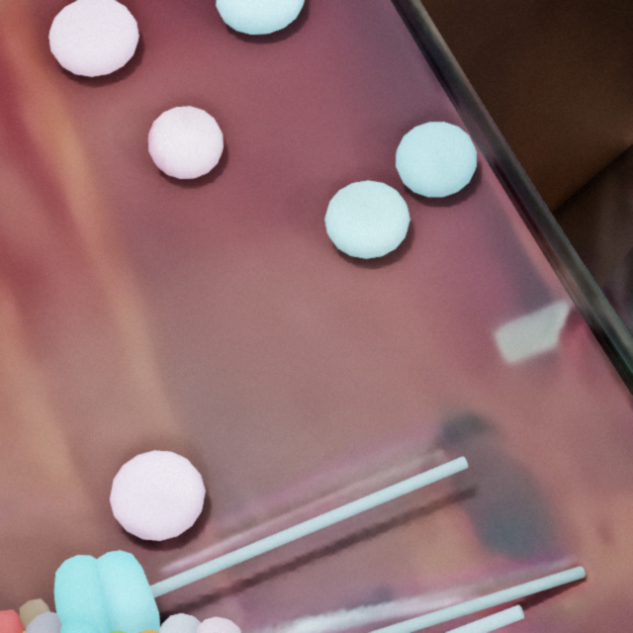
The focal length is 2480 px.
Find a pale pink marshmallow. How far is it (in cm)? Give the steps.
Position in the image: (164, 493)
Opposite edges: (111, 487), (202, 504)
Apparent size = √((202 − 111)² + (504 − 487)²) = 93 px
True size ≈ 2.4 cm
Depth = focal length × true size ÷ apparent size = 2480 × 2.4 ÷ 93 = 64.0 cm
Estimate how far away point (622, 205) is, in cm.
144.7
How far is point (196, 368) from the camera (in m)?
0.674
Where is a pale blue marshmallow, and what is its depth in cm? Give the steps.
Position in the image: (370, 222)
Opposite edges: (326, 226), (408, 212)
Apparent size = √((408 − 326)² + (226 − 212)²) = 83 px
True size ≈ 2.3 cm
Depth = focal length × true size ÷ apparent size = 2480 × 2.3 ÷ 83 = 68.7 cm
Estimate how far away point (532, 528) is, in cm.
64.2
